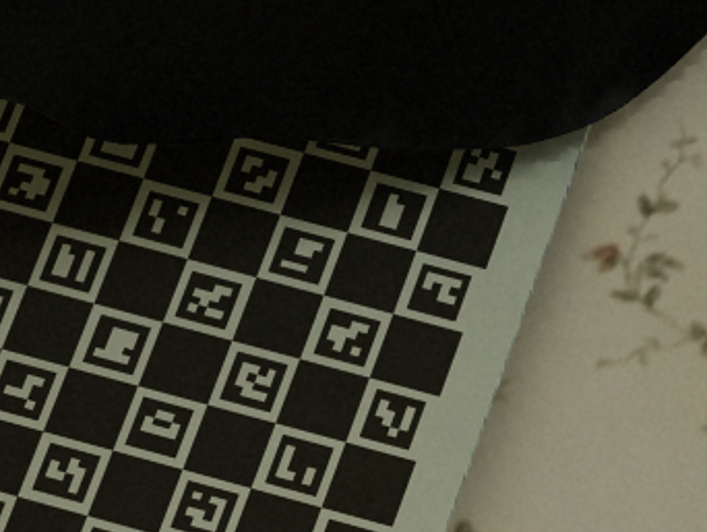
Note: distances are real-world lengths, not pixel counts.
Distance from pixel (96, 369) to pixel (294, 9)?
0.14 m
Where along the depth axis is pixel (294, 9), counting from the camera?
1.53 m
Tell me how far into the scene pixel (253, 187) sits, measured from the camera.
1.64 m
